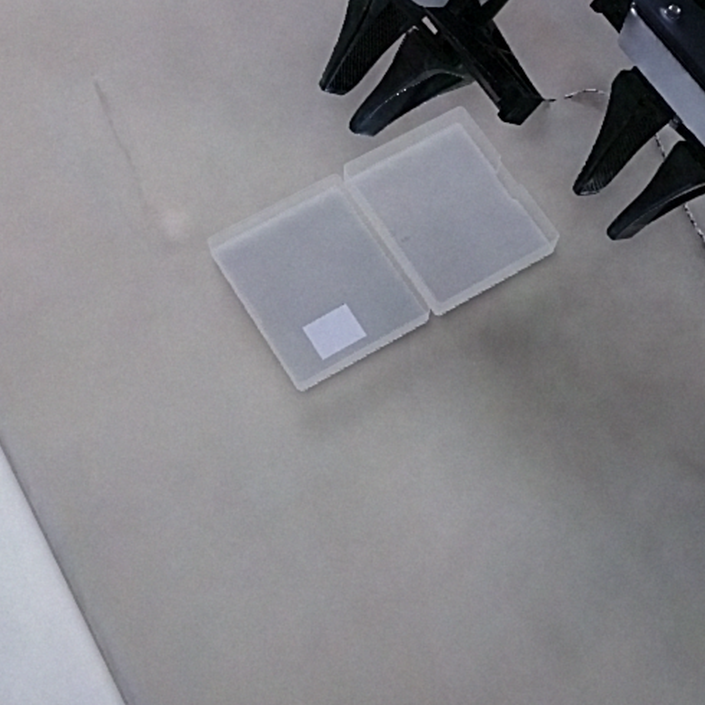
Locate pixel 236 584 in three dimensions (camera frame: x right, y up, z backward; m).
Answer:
(-0.063, -0.126, -0.624)

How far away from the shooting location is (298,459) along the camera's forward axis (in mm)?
653

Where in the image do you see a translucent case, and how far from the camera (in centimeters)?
(389, 271), 69.8 centimeters

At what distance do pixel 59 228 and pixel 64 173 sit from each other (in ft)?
0.125

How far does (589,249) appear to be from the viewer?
0.709 meters

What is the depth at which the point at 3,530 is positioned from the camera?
49.3 centimetres

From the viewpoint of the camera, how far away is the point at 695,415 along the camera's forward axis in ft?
2.189

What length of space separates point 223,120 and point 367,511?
10.69 inches

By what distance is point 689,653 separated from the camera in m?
0.612

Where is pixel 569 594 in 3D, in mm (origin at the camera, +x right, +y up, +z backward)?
(119, -133, -624)

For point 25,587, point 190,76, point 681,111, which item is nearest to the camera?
point 25,587

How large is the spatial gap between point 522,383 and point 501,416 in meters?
0.025

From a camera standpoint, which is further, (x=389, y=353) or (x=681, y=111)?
(x=389, y=353)

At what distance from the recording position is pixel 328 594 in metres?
0.622

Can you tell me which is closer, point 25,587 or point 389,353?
point 25,587

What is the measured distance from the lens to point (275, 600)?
0.621m

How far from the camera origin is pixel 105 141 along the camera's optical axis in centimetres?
73.3

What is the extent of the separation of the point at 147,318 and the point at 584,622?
306 millimetres
